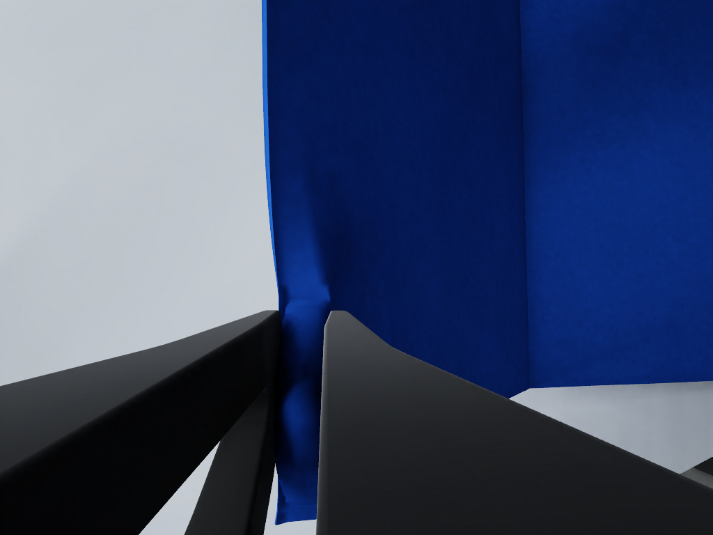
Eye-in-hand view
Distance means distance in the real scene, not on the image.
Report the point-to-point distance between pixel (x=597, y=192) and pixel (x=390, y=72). around 5.2 inches
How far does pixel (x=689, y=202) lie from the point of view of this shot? around 9.1 inches
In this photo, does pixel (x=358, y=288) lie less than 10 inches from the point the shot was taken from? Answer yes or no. yes
